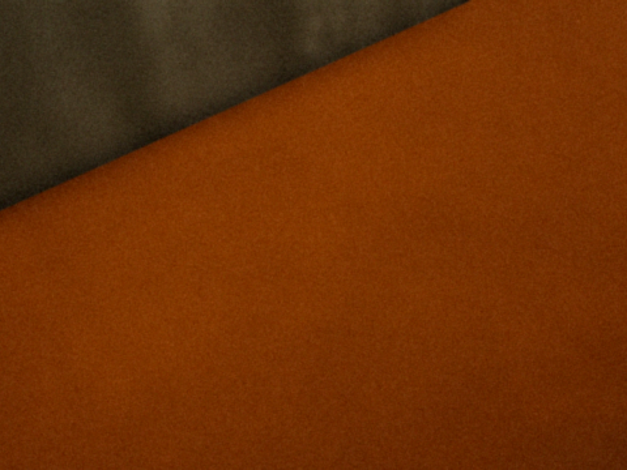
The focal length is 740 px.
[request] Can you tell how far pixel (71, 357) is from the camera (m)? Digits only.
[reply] 0.127
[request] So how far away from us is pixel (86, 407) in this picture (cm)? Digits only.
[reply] 12.1
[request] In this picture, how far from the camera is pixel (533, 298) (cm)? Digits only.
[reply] 13.9
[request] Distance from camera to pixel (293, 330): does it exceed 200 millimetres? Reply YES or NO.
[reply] NO
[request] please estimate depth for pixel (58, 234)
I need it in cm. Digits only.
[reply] 14.5
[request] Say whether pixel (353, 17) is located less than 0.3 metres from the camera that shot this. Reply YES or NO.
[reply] YES
